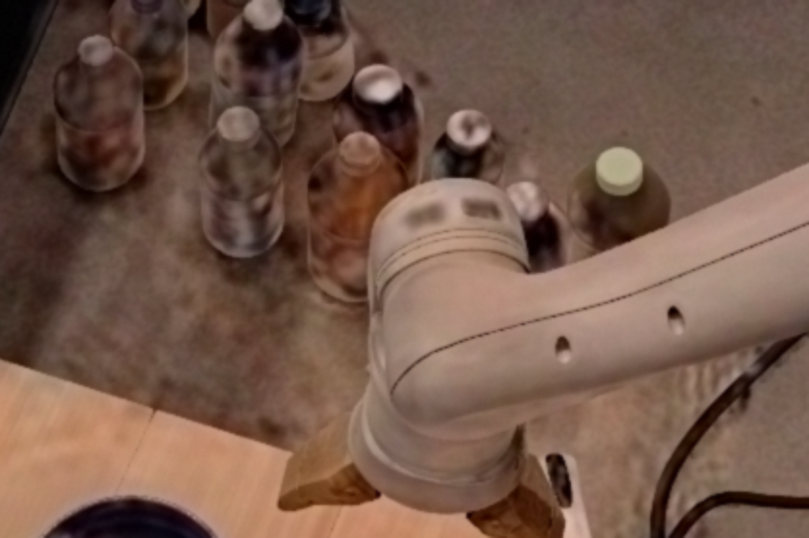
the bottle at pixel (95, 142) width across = 0.08 m
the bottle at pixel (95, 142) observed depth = 2.26 m
